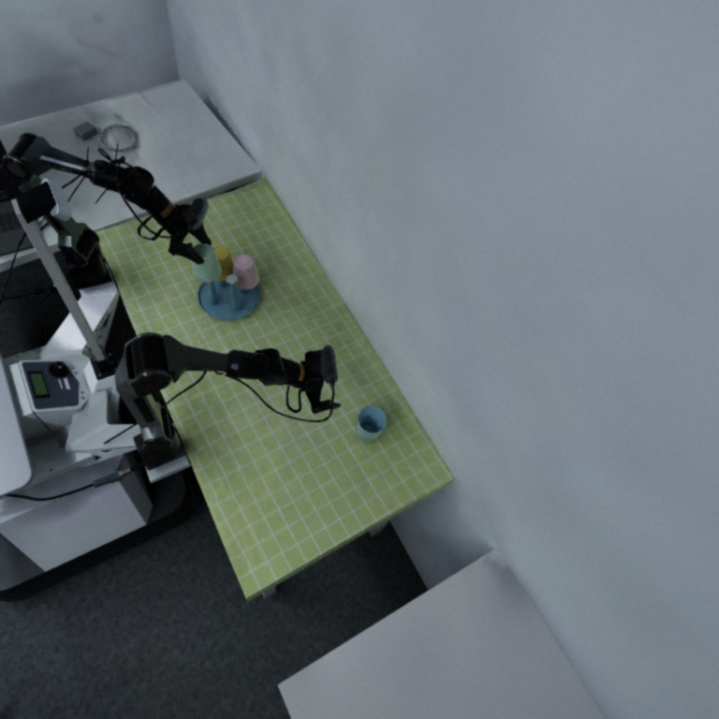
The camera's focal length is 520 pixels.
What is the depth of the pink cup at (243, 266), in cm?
147.3
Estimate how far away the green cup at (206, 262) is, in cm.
137.3
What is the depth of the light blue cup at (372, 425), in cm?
138.7
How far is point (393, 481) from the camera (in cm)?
135.3
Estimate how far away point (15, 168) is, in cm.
114.0
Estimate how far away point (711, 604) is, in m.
0.76
